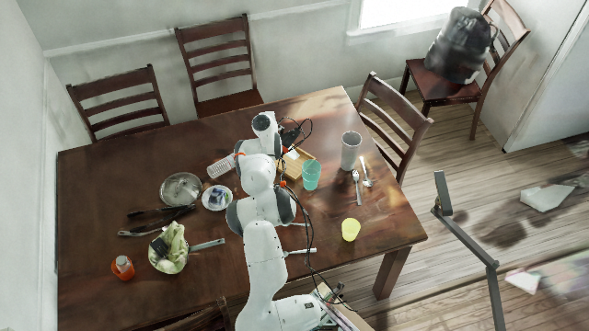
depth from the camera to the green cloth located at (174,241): 1.84 m
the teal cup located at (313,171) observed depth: 2.11 m
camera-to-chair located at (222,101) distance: 2.88 m
